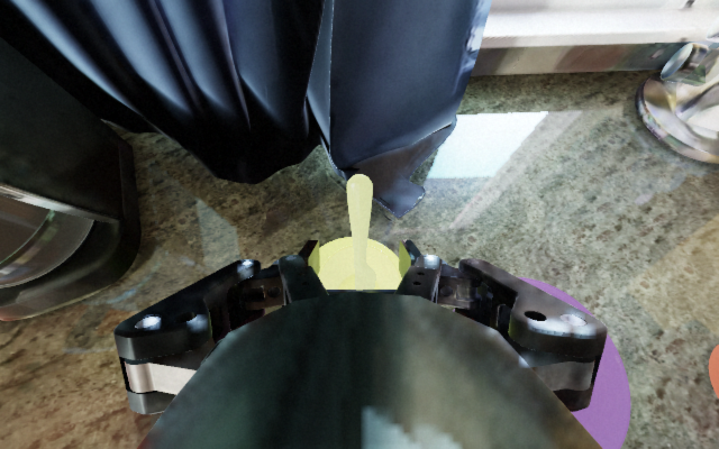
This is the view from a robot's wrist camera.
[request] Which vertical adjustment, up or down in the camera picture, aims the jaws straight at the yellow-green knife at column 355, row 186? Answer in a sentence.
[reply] Aiming the end effector at the yellow-green knife at column 355, row 186 requires, in the camera image, a move up.
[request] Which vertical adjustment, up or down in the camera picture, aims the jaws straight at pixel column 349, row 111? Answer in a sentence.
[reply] Aiming the end effector at pixel column 349, row 111 requires, in the camera image, a move up.
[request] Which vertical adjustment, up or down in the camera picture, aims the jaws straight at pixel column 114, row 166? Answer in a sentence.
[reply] Aiming the end effector at pixel column 114, row 166 requires, in the camera image, a move up.
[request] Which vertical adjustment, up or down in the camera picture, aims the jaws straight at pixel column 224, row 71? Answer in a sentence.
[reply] Aiming the end effector at pixel column 224, row 71 requires, in the camera image, a move up.
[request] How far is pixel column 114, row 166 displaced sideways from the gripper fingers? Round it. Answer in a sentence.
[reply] To line the gripper up with pixel column 114, row 166, it needs to move 13 in left.
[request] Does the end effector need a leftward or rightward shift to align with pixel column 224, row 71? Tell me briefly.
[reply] Pixel column 224, row 71 lies to the gripper's left.
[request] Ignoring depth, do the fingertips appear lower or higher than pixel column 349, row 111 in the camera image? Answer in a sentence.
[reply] The fingertips are lower in the camera image.
